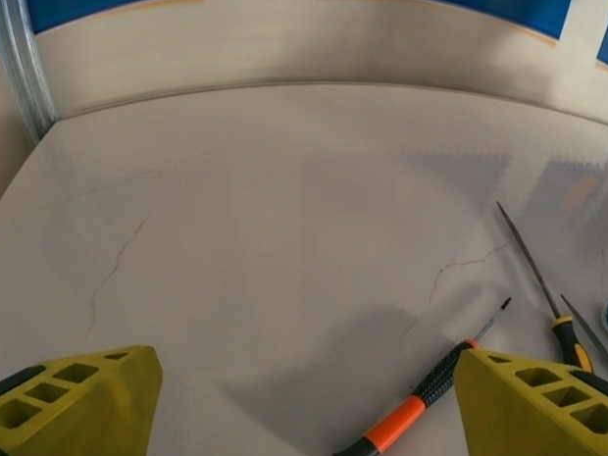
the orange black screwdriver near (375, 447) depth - 114mm
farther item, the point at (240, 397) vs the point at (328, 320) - The point at (328, 320)
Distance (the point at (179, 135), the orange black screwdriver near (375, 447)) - 309mm
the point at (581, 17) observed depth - 329mm
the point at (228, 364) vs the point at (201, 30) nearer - The point at (228, 364)
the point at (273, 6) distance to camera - 336mm
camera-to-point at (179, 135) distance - 305mm
